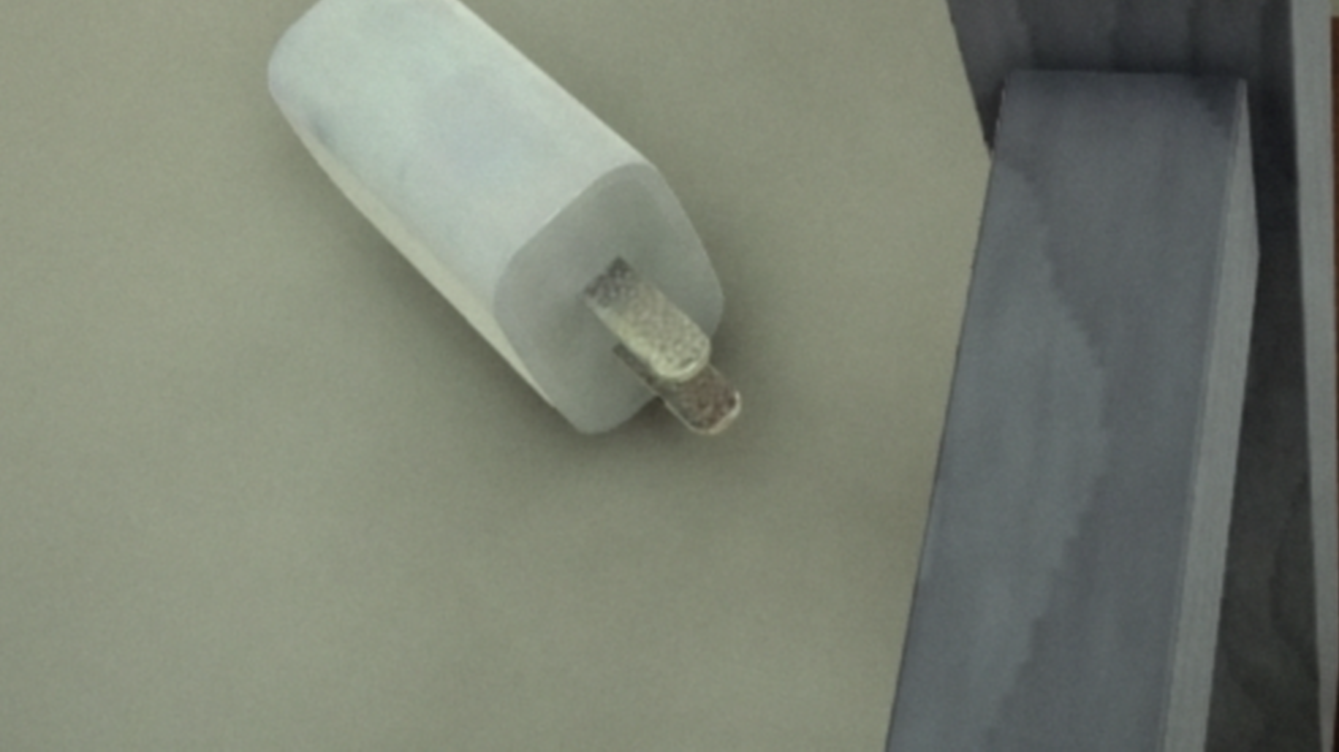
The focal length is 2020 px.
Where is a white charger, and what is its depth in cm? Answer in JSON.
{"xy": [389, 74], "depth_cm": 21.7}
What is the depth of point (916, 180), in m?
0.235
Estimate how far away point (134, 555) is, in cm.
24.6
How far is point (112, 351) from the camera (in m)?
0.263
